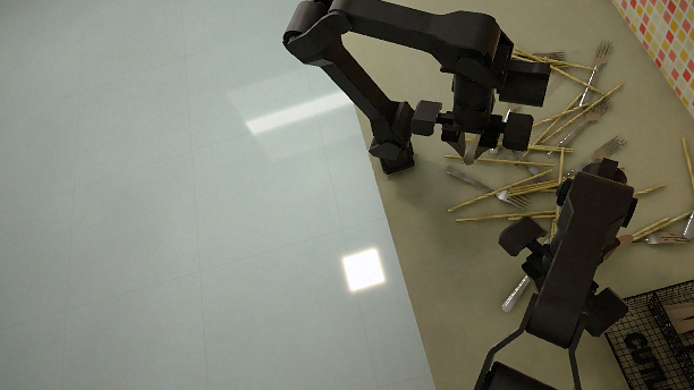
Using depth, how far is the spot at [645, 274] from the silver fork near [688, 228]? Give it in centimeters. Say it as you would aloud. eleven centimetres
Compute the norm of the vector from the spot at [400, 119] to the spot at [391, 323]. Give it in centimeters. Say it as you would aloud. one hundred five centimetres
Let me know whether the spot at [391, 323] is farther from the camera than 92 centimetres. True or false? true
Is the spot at [400, 119] nearer the camera than the spot at [92, 348], or is it the reverse? the spot at [400, 119]
What is the depth value of the spot at [292, 145]? Give it in centimeters. Say it as you would aloud. two hundred twenty-three centimetres
